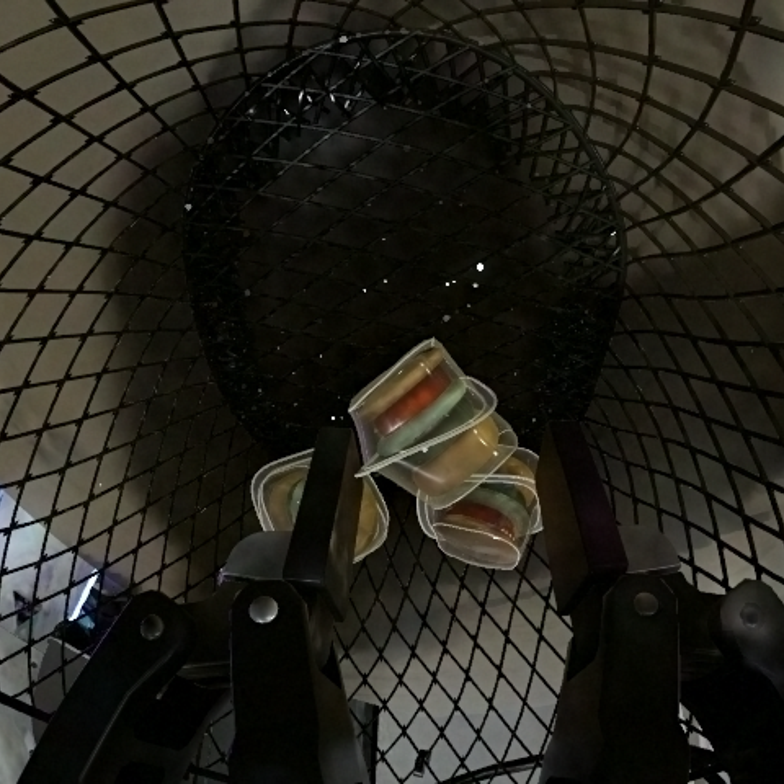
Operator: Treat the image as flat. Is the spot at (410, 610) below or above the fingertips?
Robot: Below
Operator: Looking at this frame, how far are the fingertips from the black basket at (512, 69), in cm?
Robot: 8.3 cm
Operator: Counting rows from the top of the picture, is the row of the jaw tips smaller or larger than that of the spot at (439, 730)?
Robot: Smaller
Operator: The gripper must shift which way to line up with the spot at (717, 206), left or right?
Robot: Right
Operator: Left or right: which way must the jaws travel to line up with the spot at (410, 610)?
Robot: Left
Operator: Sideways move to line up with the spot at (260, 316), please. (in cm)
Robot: 5.0 cm to the left
